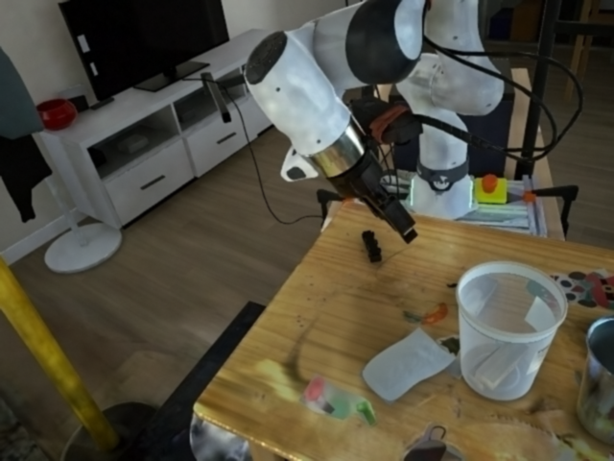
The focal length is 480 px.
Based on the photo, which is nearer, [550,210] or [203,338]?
[550,210]

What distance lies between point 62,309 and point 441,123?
6.983 ft

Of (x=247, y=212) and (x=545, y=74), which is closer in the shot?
(x=545, y=74)

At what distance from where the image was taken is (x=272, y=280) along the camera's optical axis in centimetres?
219.1

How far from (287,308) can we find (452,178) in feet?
1.99

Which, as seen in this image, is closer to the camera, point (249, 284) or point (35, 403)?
point (35, 403)

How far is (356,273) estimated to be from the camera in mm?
790

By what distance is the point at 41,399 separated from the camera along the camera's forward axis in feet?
5.99

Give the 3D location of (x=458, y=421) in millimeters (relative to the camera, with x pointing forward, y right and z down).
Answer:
(567, 179, 225)

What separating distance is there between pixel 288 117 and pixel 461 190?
2.424ft

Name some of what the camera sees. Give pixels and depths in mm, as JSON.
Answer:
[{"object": "white translucent plastic container", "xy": [507, 308], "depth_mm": 606}, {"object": "black toy vehicle", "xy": [374, 256], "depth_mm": 797}, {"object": "pale curved rectangular sheet", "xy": [416, 353], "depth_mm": 621}]

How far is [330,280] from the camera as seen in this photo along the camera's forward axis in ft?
2.57

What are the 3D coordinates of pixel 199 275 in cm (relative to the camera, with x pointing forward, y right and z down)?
(228.8, -51.6, 21.3)

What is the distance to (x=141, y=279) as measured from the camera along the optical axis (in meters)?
2.32

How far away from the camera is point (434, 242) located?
0.83 metres

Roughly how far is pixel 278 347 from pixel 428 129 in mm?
663

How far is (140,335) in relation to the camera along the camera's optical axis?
2024mm

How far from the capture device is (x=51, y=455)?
5.360 feet
